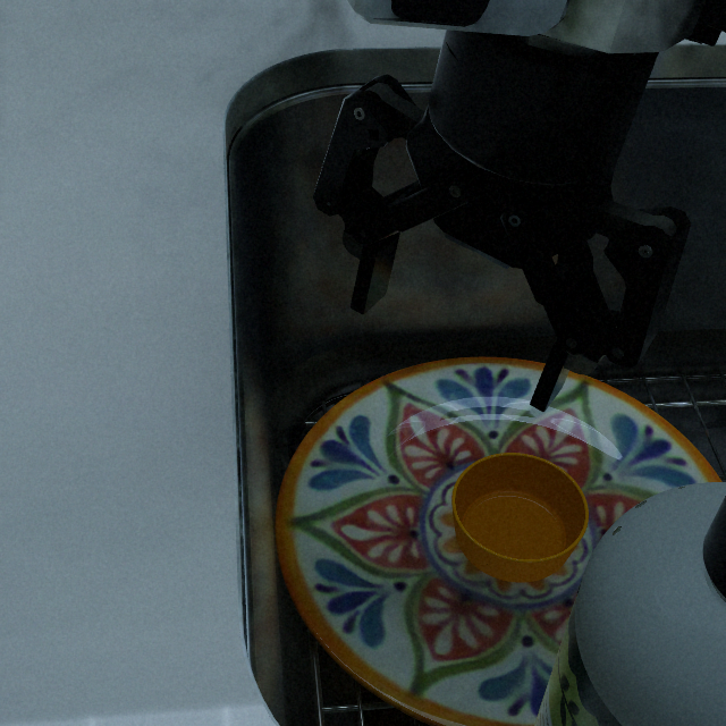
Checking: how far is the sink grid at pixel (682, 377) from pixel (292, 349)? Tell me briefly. Just about 0.261 metres.
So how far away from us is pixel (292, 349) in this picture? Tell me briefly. Approximately 0.696 metres.
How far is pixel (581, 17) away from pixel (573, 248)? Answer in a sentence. They're about 0.125 metres apart.
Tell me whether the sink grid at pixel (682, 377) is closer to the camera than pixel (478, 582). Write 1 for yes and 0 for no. 0
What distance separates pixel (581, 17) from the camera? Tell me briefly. Looks like 0.339 metres.
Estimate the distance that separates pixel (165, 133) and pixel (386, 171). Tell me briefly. 0.157 metres or so.
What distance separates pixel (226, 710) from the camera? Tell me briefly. Somewhere near 0.321 metres.
